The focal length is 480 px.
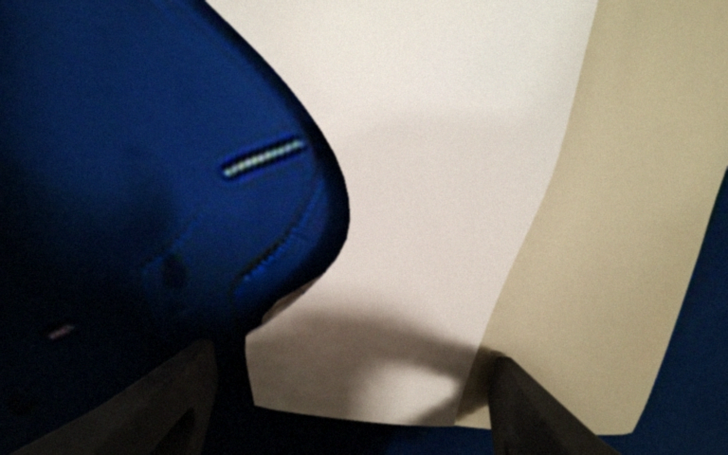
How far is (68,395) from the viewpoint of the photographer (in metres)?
0.128

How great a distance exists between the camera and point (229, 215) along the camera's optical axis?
0.332ft

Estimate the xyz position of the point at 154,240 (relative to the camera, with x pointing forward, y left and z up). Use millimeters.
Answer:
(105, 45, -3)

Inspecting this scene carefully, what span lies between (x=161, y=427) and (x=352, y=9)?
0.078 metres

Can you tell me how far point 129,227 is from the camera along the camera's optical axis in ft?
0.339

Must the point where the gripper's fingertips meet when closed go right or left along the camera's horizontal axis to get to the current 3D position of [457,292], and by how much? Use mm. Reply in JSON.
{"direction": "right", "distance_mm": 22}

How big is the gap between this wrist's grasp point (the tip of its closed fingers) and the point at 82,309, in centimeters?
6.6

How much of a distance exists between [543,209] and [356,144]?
0.038m

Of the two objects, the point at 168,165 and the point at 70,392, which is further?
the point at 70,392

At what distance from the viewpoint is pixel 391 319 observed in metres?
0.104

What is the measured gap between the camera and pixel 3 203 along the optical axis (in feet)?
0.333

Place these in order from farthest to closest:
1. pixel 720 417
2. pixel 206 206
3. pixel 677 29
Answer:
pixel 720 417, pixel 206 206, pixel 677 29

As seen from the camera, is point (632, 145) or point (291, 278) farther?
point (291, 278)

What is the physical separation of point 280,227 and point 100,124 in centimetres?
4.0

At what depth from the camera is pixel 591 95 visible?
8.2 cm

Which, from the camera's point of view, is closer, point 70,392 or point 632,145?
point 632,145

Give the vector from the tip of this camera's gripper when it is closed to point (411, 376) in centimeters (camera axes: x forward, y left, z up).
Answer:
(-0.2, -1.4, -0.1)

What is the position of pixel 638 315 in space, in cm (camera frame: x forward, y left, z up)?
(10.3, -5.9, -1.9)

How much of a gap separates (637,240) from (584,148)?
0.024 m

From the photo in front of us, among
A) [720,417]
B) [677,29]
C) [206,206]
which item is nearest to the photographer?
[677,29]

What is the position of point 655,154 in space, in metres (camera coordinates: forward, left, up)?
(0.086, -0.052, 0.013)

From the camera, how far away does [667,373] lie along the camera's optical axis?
0.118 meters

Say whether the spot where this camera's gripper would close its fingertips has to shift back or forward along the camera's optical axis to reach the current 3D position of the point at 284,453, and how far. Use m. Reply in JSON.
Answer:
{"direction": "forward", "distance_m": 0.023}

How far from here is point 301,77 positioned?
80 mm

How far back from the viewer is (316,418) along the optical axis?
0.424ft
